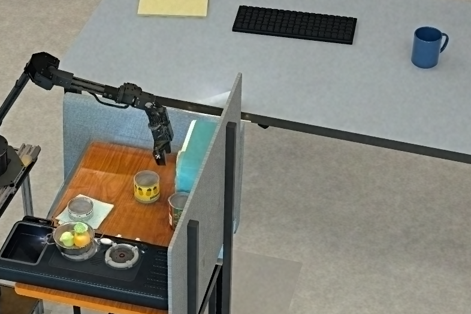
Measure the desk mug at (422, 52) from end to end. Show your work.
Physical size ≈ 12.1 cm
Edges: (416, 66), (435, 28)
Size in pixels = sqrt((435 - 416)^2 + (66 - 28)^2) = 42 px
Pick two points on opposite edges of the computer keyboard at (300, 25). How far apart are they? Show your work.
Physical size ≈ 35.8 cm
Edges: (235, 18), (354, 31)
Size in pixels = sqrt((354 - 235)^2 + (31 - 18)^2) = 120 px
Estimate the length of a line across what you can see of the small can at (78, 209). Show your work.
Physical size ≈ 6.5 cm
Edges: (67, 209), (93, 209)
Size in pixels = 93 - 67 = 26 px
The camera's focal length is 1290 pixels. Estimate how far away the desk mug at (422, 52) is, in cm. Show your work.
Distance = focal length * physical size / size in pixels = 1290 * 12.1 / 42 = 371.6 cm
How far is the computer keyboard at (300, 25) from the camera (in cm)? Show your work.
Distance = focal length * physical size / size in pixels = 1290 * 35.8 / 120 = 384.8 cm
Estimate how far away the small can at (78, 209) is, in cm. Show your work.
Distance = focal length * physical size / size in pixels = 1290 * 6.5 / 26 = 322.5 cm
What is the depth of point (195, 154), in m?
3.234
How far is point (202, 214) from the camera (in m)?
3.032
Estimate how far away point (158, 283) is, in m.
3.050
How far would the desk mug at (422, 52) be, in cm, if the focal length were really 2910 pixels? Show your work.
Distance = focal length * physical size / size in pixels = 2910 * 12.1 / 42 = 838.4 cm
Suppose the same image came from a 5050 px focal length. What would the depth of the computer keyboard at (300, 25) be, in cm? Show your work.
Distance = focal length * physical size / size in pixels = 5050 * 35.8 / 120 = 1506.6 cm
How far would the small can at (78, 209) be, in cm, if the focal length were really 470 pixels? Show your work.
Distance = focal length * physical size / size in pixels = 470 * 6.5 / 26 = 117.5 cm
